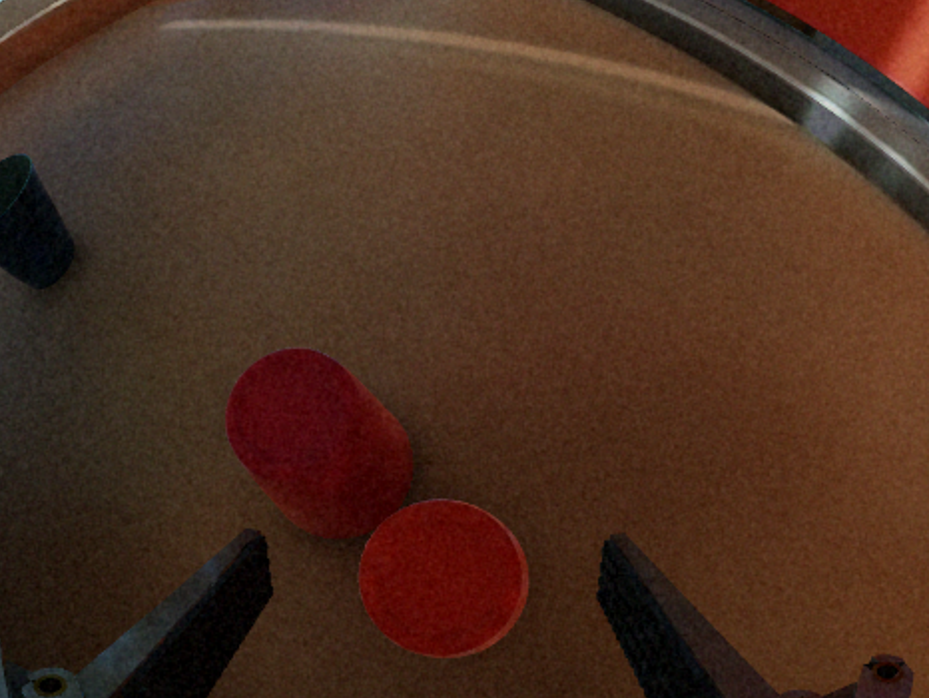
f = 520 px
1. is the pink plastic cup located at column 327, row 469 left of the jaws
(Y/N)
Y.
2. Still short of the blue plastic cup located at column 8, row 214 after the jaws advance 4 cm straight ahead? (Y/N)
Y.
3. Determine the left-right offset of the point at column 319, row 415 from the fingertips. (in cm)
left: 4.2
4. The blue plastic cup located at column 8, row 214 is on the left or the right of the end effector?
left
5. Is the point at column 48, row 256 on the left or right of the gripper as seen in the photo?
left
6. What's the forward offset of the point at column 48, row 256 from the fingertips along the tool axis? (in cm) Leave out the unit.
14.8
